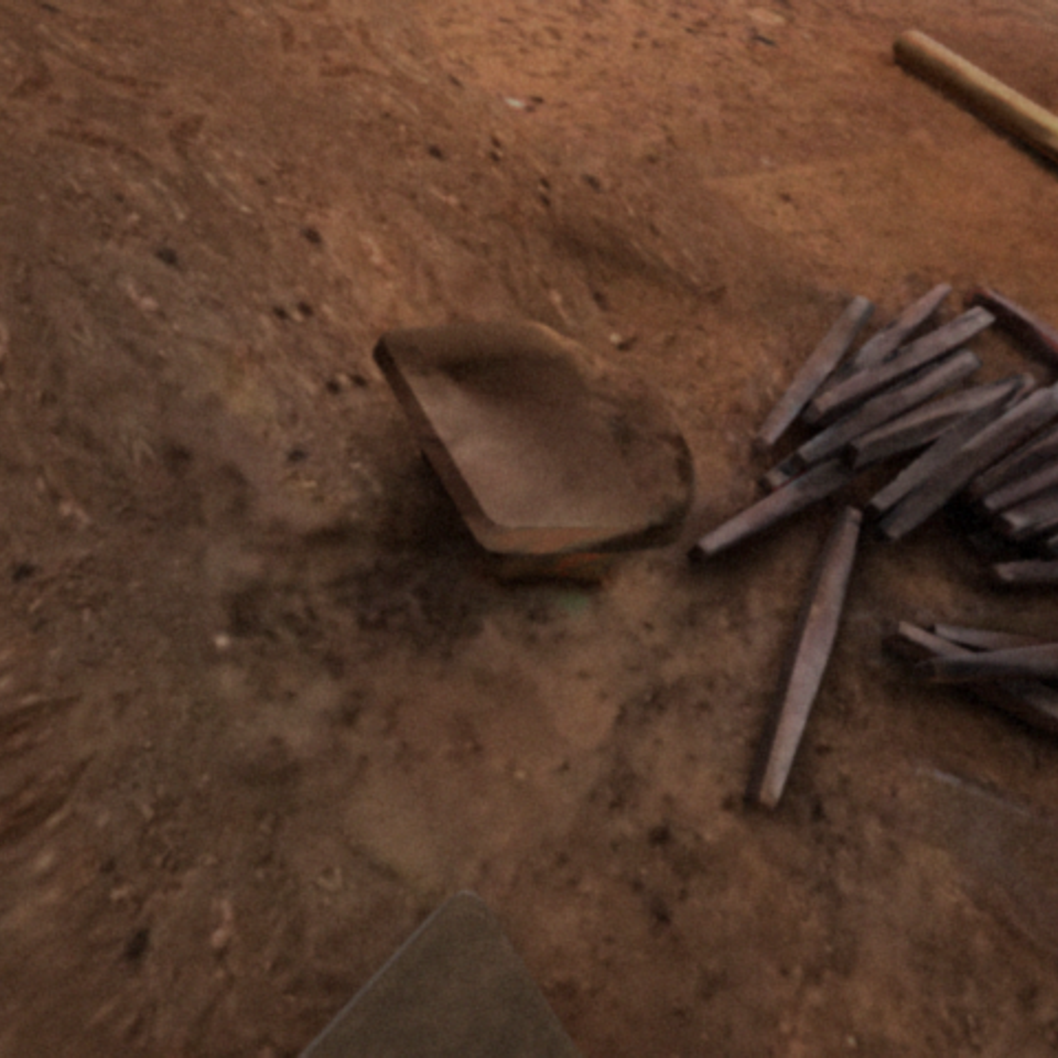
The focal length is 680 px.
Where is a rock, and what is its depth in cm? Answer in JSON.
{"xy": [519, 422], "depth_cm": 34.4}
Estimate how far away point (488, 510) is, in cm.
31.9
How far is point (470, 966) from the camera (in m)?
0.20
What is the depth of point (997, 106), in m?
0.76
